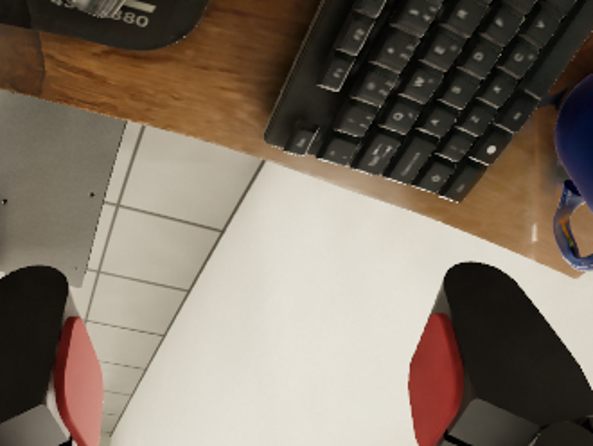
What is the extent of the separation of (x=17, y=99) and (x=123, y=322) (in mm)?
1253

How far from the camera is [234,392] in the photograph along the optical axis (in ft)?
3.277

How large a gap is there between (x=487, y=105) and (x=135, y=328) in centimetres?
168.4

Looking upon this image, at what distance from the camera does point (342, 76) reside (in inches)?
7.59

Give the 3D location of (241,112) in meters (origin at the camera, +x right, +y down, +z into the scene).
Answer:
(-0.026, -0.054, 0.227)

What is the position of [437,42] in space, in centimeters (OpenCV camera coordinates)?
(6.0, -7.7, 18.7)

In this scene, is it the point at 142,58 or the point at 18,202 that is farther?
the point at 18,202

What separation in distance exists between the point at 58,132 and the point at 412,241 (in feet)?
1.658

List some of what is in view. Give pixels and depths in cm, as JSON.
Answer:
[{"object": "black keyboard", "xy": [408, 69], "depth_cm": 19.9}]

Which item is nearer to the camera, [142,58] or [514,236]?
[142,58]

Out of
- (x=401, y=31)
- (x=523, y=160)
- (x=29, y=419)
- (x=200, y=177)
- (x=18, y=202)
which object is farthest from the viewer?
(x=200, y=177)

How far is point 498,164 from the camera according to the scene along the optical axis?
0.270m

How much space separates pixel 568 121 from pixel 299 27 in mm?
152

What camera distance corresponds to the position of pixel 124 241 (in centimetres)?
134.3

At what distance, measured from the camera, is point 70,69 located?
0.195 metres

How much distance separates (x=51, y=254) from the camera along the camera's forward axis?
77.5 cm

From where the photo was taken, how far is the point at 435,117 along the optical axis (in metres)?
0.216

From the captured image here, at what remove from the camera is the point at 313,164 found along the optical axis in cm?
25.7
